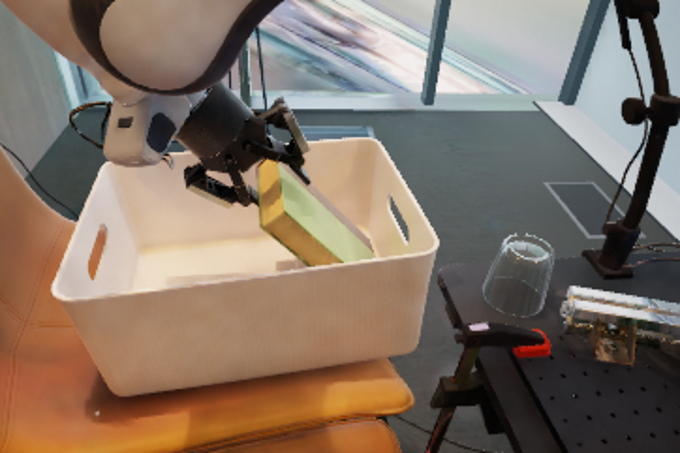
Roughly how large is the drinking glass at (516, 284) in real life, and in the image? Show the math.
Physical size ≈ 10.1 cm
Edges: (507, 313), (533, 235)
Apparent size = √((533 − 507)² + (313 − 235)²) = 82 px
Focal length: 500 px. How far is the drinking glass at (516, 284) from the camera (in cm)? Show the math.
Depth = focal length × physical size / apparent size = 500 × 10.1 / 82 = 61.6 cm
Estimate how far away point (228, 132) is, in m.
0.482
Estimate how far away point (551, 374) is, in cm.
53.8
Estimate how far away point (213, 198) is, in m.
0.559
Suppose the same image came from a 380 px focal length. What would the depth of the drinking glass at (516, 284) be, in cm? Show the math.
Depth = focal length × physical size / apparent size = 380 × 10.1 / 82 = 46.8 cm
